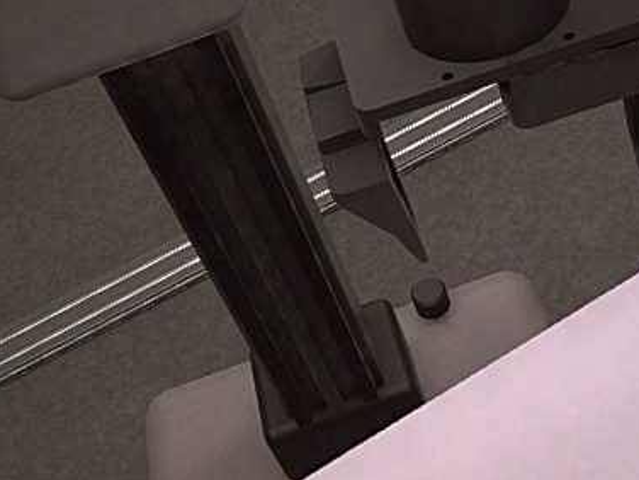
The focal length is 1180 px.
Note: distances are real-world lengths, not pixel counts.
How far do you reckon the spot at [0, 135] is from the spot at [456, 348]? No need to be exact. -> approximately 1.2 metres
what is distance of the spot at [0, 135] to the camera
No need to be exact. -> approximately 2.1 metres
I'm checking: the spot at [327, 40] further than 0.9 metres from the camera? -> yep
